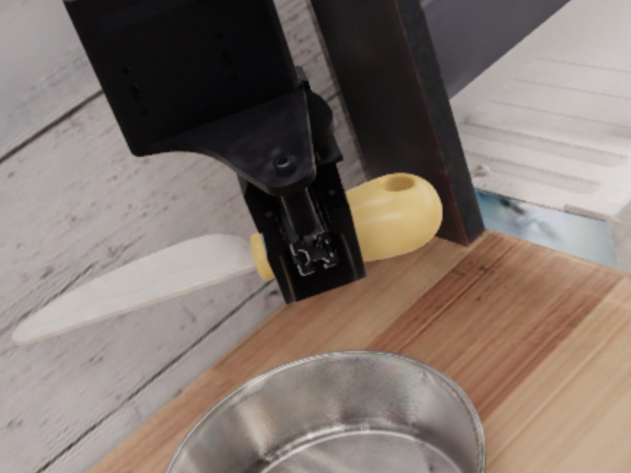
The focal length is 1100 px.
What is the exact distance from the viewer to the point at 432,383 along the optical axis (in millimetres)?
346

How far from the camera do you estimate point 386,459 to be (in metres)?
0.362

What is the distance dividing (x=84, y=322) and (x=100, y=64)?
0.307ft

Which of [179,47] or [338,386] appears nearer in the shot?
[179,47]

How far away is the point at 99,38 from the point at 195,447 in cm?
15.2

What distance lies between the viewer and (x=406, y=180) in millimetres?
323

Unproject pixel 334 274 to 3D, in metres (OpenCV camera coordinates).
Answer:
(0.005, 0.011, 0.313)

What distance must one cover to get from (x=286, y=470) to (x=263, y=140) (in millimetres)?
148

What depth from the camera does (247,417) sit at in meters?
0.368

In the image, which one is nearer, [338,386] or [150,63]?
[150,63]

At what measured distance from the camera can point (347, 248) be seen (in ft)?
0.996

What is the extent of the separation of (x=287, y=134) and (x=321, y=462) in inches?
5.74

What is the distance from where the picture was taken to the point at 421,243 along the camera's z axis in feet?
1.034

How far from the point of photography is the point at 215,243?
1.106 ft

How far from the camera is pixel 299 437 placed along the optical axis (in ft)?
1.243

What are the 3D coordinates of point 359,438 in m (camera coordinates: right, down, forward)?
(0.014, 0.067, 0.373)
